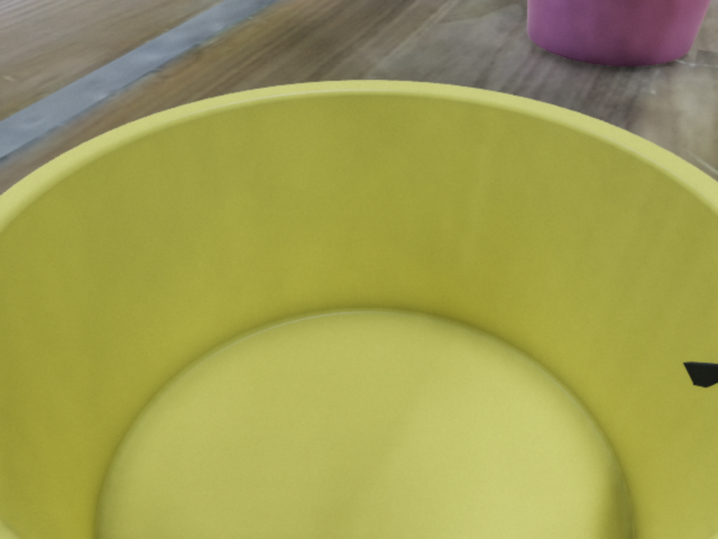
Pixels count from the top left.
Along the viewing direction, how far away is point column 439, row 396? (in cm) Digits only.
11.3
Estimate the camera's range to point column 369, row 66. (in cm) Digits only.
23.8
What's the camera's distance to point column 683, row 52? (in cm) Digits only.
23.8
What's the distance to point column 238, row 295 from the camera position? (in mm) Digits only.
120
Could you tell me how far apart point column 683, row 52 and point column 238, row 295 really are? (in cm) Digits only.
19.2
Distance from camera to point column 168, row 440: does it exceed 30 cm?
No.
